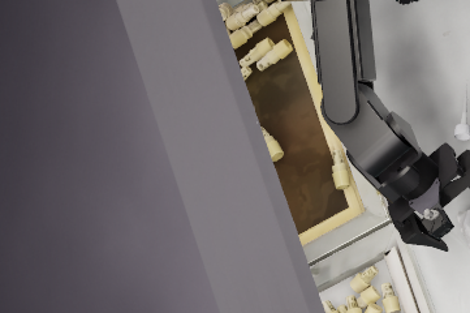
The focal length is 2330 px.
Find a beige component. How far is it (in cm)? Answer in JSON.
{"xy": [340, 179], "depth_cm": 304.6}
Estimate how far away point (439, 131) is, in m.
3.02
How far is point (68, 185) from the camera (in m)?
2.86
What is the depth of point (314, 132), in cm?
310.5
